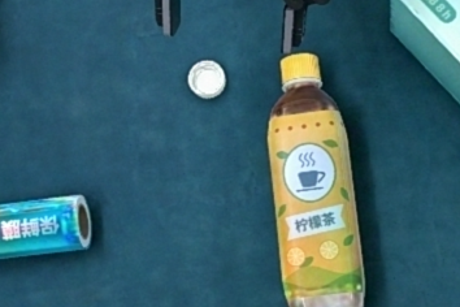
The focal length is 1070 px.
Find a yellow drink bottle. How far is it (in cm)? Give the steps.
Location: (324, 202)
Edge pixels: (275, 205), (354, 196)
Apparent size = √((354 − 275)² + (205 − 196)²) = 80 px
Actual size ≈ 6.0 cm
Distance from the camera = focal length × actual size ÷ apparent size = 1070 × 6.0 ÷ 80 = 80.2 cm
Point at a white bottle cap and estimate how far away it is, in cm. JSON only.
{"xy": [209, 82], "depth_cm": 89.1}
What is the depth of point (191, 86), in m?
0.883
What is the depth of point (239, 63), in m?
0.892
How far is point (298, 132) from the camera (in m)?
0.809
